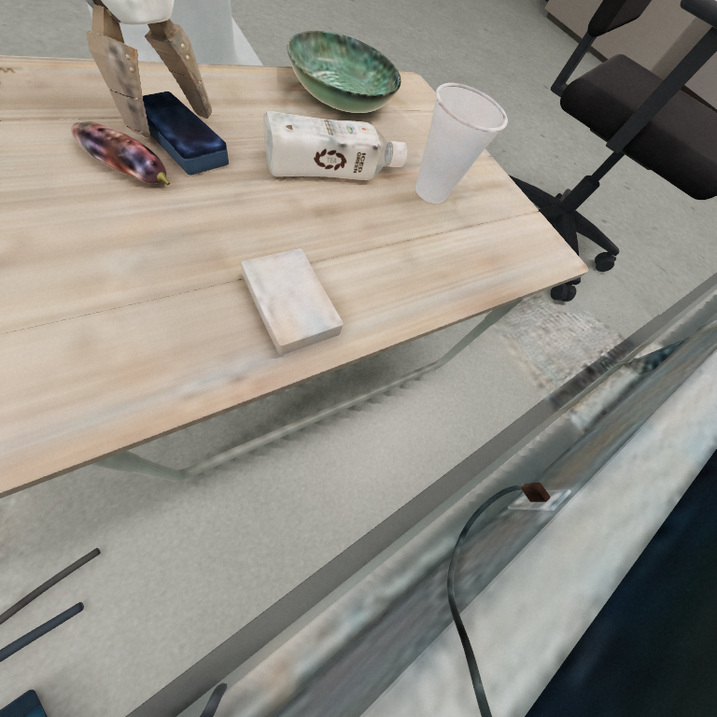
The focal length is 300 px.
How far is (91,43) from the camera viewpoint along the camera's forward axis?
0.331m

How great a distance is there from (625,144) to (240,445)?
120.4 cm

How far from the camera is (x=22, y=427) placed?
248 mm

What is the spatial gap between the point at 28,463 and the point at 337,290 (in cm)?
32.0

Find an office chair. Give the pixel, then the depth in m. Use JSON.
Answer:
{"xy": [630, 120], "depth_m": 0.747}

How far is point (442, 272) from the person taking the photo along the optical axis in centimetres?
43.7

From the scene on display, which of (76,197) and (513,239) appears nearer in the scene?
(76,197)

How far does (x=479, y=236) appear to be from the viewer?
1.614 feet

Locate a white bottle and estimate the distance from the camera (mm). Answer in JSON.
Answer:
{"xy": [291, 147], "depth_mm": 405}

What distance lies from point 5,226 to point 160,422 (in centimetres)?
27.6

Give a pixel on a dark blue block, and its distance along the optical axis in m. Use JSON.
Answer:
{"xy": [185, 141], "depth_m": 0.387}

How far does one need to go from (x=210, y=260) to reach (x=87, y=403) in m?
0.189

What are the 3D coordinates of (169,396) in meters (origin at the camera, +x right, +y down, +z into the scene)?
(-0.176, 0.035, 0.283)

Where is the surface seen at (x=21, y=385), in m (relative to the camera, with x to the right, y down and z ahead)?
(-0.288, 0.023, 0.260)

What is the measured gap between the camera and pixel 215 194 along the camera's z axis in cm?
40.1

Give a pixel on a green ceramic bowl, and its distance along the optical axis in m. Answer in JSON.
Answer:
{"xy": [351, 68], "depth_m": 0.601}

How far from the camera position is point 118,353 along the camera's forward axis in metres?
0.289

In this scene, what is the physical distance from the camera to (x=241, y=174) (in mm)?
428

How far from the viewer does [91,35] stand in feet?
1.070

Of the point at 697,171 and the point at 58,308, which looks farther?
the point at 697,171

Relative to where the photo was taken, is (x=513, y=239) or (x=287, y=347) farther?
(x=513, y=239)

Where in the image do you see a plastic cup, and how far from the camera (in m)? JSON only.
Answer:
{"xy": [476, 113], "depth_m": 0.440}

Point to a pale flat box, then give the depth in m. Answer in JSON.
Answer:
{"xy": [279, 290], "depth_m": 0.332}
